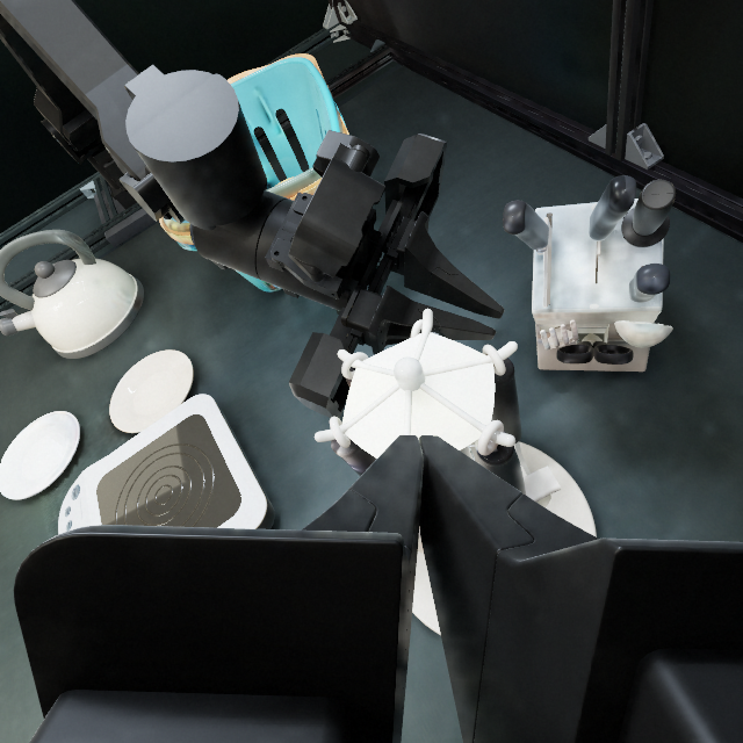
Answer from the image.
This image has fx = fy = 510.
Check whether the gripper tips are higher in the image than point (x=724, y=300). no
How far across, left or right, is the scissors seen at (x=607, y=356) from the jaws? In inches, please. 5.1 inches to the right
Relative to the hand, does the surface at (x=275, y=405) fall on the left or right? left
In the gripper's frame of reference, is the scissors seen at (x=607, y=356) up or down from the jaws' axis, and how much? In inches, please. 1.4 inches down
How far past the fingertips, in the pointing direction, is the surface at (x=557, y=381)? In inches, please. about 10.6 inches
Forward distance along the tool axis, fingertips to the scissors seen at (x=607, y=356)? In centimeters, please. about 19.2 centimeters
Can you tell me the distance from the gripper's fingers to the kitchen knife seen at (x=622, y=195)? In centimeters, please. about 19.1 centimeters
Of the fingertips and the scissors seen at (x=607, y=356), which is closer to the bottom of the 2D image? the fingertips
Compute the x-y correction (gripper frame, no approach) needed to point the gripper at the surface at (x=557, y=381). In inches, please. 5.1 inches to the right; 3.1 inches down
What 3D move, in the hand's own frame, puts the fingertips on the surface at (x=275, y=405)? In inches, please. 4.0 inches to the left; 4.9 inches down; 13.0 inches forward
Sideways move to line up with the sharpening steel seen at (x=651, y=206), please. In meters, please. 0.119 meters to the right
